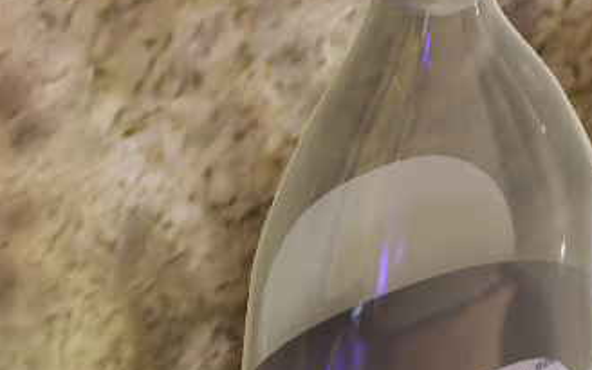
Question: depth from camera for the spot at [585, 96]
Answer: Estimated at 1.4 m.

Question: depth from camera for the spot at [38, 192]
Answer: Estimated at 1.2 m.

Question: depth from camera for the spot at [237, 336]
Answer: Estimated at 1.3 m.

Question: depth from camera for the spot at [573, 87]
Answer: Estimated at 1.4 m.

